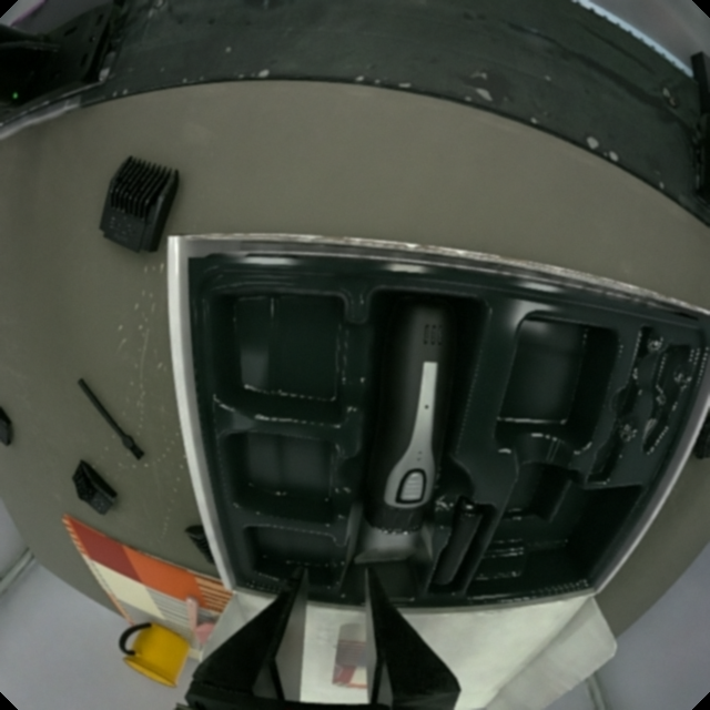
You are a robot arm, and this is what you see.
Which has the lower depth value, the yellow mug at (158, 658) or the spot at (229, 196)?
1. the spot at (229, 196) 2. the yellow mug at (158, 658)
1
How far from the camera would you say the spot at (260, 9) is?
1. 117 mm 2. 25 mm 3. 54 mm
1
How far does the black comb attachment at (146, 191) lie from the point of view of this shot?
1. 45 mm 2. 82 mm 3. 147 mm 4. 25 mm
3
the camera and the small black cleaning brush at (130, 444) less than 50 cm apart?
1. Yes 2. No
1
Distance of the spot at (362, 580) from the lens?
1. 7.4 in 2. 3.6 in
1
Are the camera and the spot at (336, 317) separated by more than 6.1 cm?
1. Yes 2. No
1
